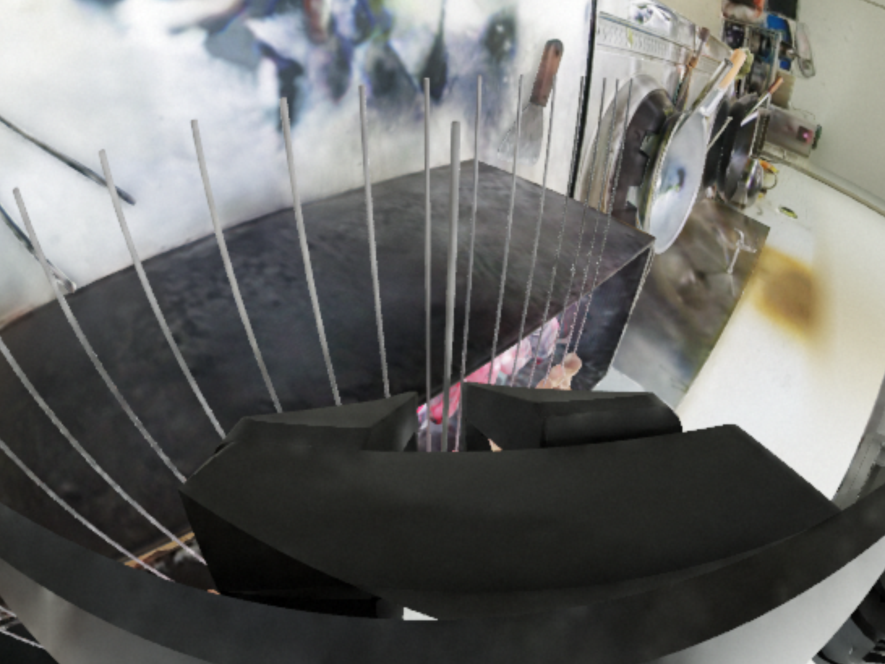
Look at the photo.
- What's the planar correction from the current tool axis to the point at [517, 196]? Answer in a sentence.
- Aligning the claw with the point at [517, 196] in the end effector's frame takes 86 mm right and 77 mm up.
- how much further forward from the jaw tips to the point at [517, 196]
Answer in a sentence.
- Along the tool axis, the point at [517, 196] sits beyond the tool tip by 301 mm.
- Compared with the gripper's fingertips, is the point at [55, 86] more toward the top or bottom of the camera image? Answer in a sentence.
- The point at [55, 86] is closer to the top edge than the gripper's fingertips.
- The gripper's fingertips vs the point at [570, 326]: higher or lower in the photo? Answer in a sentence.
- In the photo, the gripper's fingertips appear lower than the point at [570, 326].
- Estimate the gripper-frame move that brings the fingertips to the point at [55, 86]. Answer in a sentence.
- The hand-frame displacement from the fingertips to the point at [55, 86] is 277 mm left, 171 mm up and 93 mm forward.
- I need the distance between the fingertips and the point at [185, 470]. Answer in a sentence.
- The Euclidean distance from the gripper fingertips to the point at [185, 470] is 129 mm.
